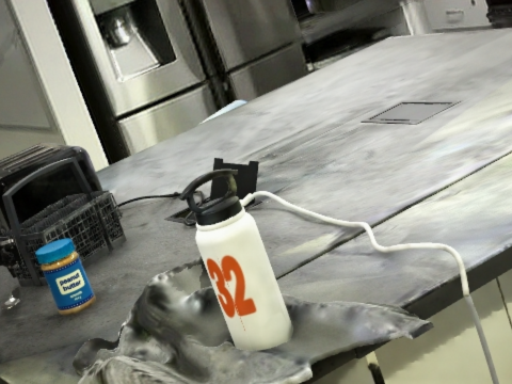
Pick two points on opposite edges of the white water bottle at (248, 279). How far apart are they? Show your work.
Real size ≈ 8.9 cm
Edge pixels: (215, 292), (272, 271)
Size in the image = sqrt((272 - 215)^2 + (292 - 271)^2) = 61 px
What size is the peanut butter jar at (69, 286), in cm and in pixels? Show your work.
Real size ≈ 10.5 cm
Edge pixels: (59, 261), (80, 312)
Size in the image = sqrt((80 - 59)^2 + (312 - 261)^2) = 55 px
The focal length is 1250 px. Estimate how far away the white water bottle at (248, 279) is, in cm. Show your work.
Distance = focal length * real size / size in the image = 1250 * 8.9 / 61 = 182.4 cm
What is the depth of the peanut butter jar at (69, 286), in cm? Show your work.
Distance = focal length * real size / size in the image = 1250 * 10.5 / 55 = 238.6 cm
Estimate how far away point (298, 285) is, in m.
2.089
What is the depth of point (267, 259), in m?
1.818
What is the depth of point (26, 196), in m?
2.878
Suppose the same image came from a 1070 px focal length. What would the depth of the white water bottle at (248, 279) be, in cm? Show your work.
Distance = focal length * real size / size in the image = 1070 * 8.9 / 61 = 156.1 cm
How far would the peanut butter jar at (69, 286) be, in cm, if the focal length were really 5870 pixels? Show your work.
Distance = focal length * real size / size in the image = 5870 * 10.5 / 55 = 1120.6 cm
